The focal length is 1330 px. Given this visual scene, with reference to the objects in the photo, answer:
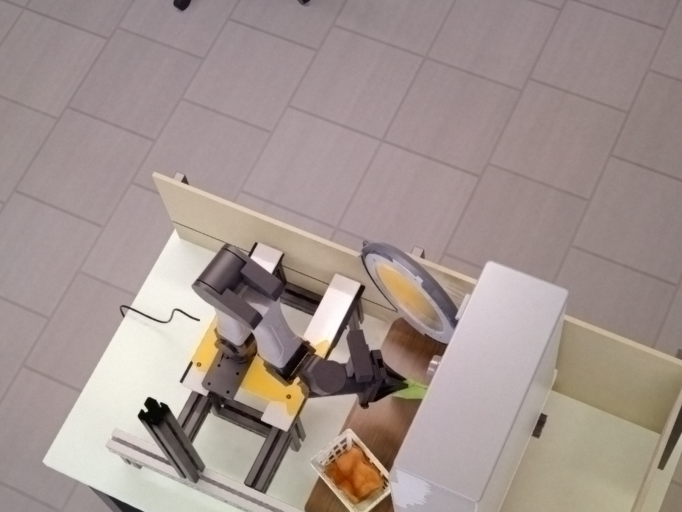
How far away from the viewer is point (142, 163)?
3.841m

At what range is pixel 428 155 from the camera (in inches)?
148.60

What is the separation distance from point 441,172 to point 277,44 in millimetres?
659

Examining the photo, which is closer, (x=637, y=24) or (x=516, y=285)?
(x=516, y=285)

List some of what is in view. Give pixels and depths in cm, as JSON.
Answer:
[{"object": "white plastic basket", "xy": [314, 463], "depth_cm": 246.7}, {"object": "orange towel", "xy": [364, 475], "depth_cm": 247.0}, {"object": "washing machine door", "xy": [422, 311], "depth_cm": 242.4}]

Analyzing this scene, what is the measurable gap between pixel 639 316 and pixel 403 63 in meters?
1.024

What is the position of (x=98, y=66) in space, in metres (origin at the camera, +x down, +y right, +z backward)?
(-0.570, -0.729, -3.997)

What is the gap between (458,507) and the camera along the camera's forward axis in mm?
2065

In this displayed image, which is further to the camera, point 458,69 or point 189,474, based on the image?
point 458,69

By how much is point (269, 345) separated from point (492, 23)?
1.960 meters

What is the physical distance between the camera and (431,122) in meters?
3.819

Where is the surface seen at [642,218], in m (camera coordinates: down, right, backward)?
(-0.104, 0.826, -3.636)

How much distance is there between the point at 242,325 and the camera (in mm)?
2329

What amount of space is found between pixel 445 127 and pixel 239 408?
4.713 ft

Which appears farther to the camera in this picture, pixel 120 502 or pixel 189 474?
pixel 120 502

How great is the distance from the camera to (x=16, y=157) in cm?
388.6

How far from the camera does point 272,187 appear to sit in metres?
3.772

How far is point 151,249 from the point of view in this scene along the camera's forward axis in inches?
146.52
